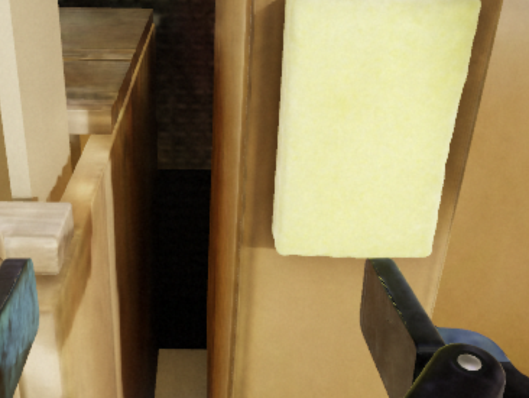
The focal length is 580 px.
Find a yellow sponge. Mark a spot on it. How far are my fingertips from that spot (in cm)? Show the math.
Where the fingertips would meet: pixel (199, 262), depth ≈ 16.5 cm
Yellow sponge: pixel (377, 178), depth ≈ 24.0 cm
Forward = object depth - fingertip depth = 24.0 - 16.5 = 7.5 cm
Right of the fingertips ≈ 7.4 cm
Down from the fingertips ≈ -2.0 cm
Total distance = √(forward² + right² + down²) = √(7.5² + 7.4² + (-2.0)²) = 10.7 cm
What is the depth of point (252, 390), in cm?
31.8
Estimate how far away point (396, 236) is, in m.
0.251
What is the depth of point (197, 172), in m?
1.032
